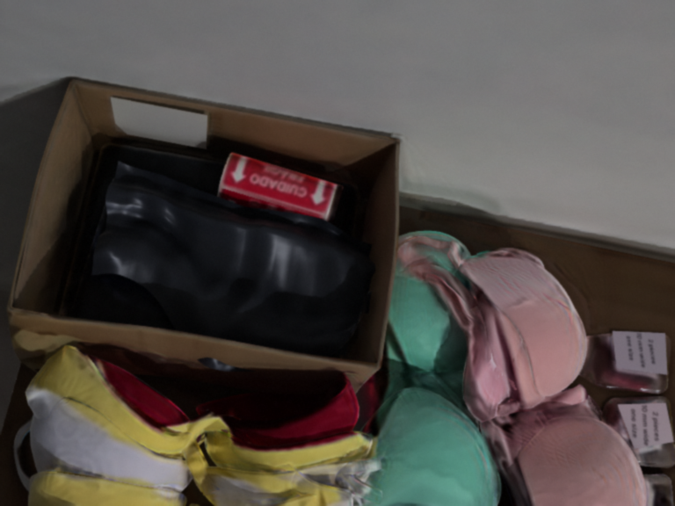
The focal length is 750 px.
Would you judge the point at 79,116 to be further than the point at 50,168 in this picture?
Yes

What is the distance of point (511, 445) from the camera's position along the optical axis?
0.695 m

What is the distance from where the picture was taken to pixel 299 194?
702 mm

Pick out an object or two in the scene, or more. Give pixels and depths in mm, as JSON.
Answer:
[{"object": "pale pink bras", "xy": [506, 392], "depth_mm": 724}, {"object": "black plastic packet", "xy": [320, 291], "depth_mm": 691}]

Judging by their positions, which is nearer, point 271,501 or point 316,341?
point 271,501

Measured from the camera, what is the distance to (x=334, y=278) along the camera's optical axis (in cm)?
68.6

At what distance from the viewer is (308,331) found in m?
0.669

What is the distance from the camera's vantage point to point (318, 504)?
23.07 inches

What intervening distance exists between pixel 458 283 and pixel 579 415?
197 millimetres

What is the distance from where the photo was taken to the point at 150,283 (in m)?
0.658

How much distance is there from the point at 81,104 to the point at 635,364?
616 millimetres

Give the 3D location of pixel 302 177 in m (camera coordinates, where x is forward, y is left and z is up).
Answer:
(0.710, 0.033, 0.072)

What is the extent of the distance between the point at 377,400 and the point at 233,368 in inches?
6.18

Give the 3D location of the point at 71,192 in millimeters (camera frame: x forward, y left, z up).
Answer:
(708, 252, 57)

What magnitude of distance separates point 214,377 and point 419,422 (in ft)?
0.630

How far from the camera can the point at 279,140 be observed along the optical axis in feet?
2.380

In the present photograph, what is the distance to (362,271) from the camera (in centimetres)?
68.4
